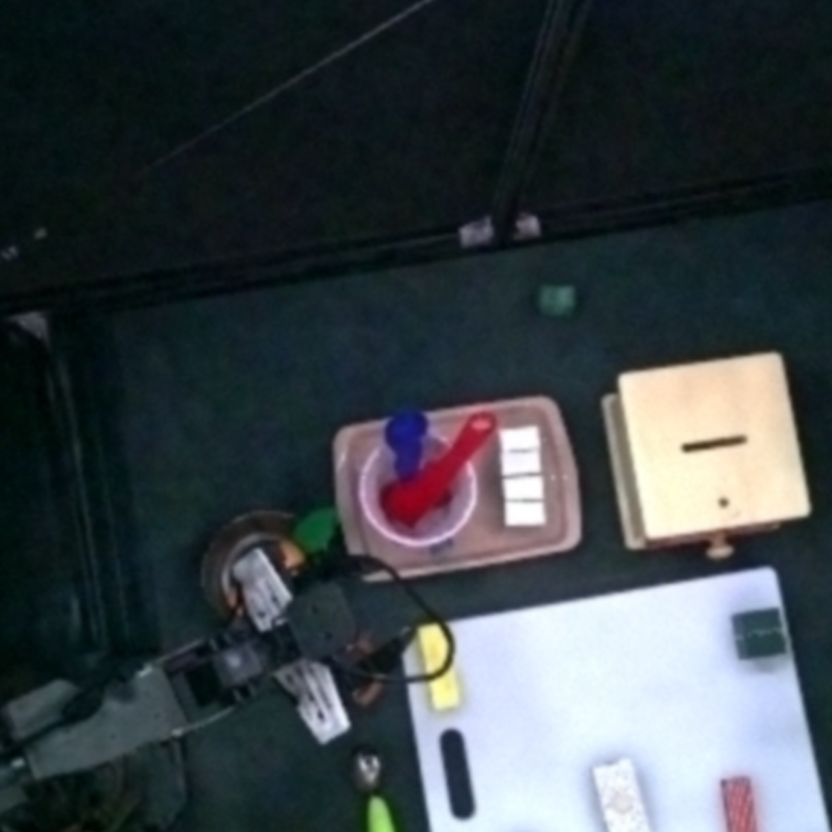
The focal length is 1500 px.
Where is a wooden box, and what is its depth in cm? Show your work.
Position in the image: (696, 480)
Edge pixels: (689, 365), (723, 556)
Apparent size = √((723 − 689)² + (556 − 365)²) = 194 px
Real size ≈ 17.7 cm
Distance = focal length × real size ÷ apparent size = 1500 × 17.7 ÷ 194 = 136.9 cm
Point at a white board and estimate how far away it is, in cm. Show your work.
Position in the image: (725, 707)
Edge pixels: (423, 784), (805, 710)
Apparent size = √((805 − 423)² + (784 − 710)²) = 389 px
Real size ≈ 36.2 cm
Distance = focal length × real size ÷ apparent size = 1500 × 36.2 ÷ 389 = 139.6 cm
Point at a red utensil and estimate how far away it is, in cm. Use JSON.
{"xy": [424, 497], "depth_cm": 136.4}
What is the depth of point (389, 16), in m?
0.977
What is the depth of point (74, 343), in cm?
143.9
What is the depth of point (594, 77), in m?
1.142
